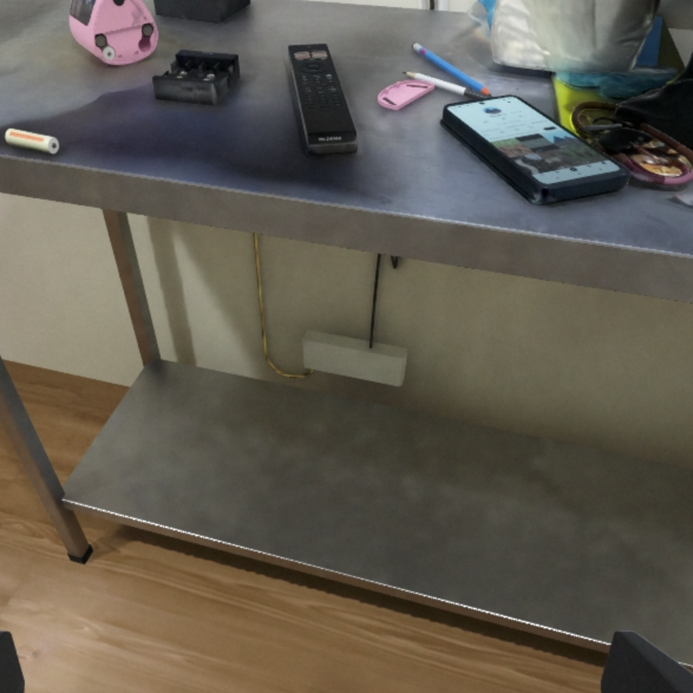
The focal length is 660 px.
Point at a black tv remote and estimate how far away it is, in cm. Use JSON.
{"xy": [318, 65], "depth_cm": 69.7}
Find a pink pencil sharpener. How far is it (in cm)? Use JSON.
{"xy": [118, 17], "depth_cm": 71.8}
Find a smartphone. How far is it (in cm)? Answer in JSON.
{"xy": [579, 170], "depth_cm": 52.9}
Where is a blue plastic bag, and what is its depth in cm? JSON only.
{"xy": [644, 66], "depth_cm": 68.6}
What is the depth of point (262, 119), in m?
0.645
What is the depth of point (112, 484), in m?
1.217
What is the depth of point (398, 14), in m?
0.864
